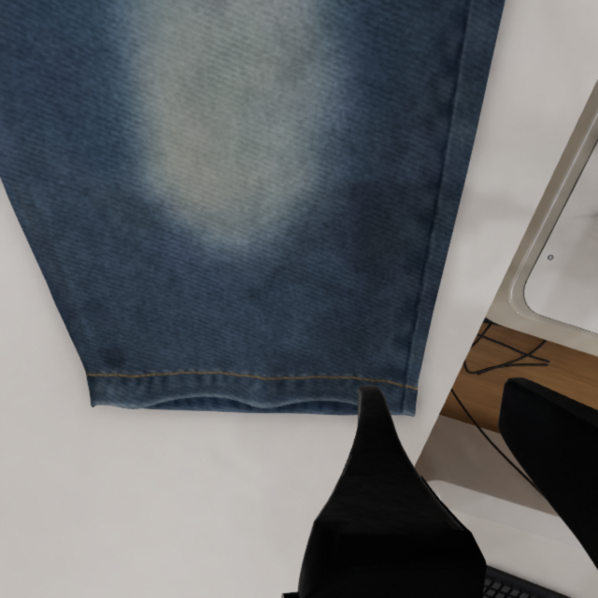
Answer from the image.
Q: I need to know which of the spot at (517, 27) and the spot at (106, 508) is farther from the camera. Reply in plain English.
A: Of the spot at (517, 27) and the spot at (106, 508), the one with the larger depth is the spot at (106, 508).
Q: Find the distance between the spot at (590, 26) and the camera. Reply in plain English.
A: The range from the camera to the spot at (590, 26) is 14.1 cm.
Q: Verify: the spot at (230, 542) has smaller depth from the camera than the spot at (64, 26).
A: No
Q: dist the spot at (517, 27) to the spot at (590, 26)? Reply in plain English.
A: The spot at (590, 26) lies at a distance from the spot at (517, 27) of about 3.0 cm.
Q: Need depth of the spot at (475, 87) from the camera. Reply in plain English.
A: Along the camera's viewing axis, the spot at (475, 87) is 14.5 cm out.
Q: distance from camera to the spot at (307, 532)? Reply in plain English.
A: Looking through the camera, the spot at (307, 532) is about 21.6 cm away.
